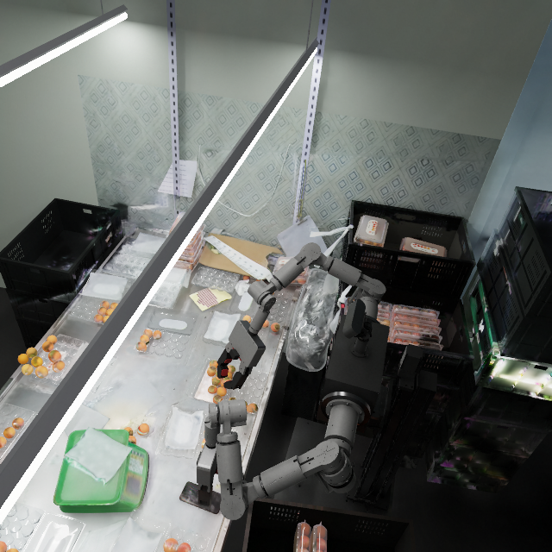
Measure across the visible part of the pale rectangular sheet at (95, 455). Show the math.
Physical size ≈ 13.3 cm
Edges: (87, 468), (109, 437)
Size in pixels = √((109 − 87)² + (468 − 437)²) = 38 px
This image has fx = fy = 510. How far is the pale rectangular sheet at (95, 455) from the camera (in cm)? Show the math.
Depth = focal length × physical size / size in pixels = 510 × 13.3 / 38 = 178.5 cm
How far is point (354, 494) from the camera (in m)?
2.28
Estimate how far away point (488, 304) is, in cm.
231.8
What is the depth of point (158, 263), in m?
0.96
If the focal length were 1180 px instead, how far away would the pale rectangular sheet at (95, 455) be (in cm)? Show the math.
Depth = focal length × physical size / size in pixels = 1180 × 13.3 / 38 = 413.0 cm
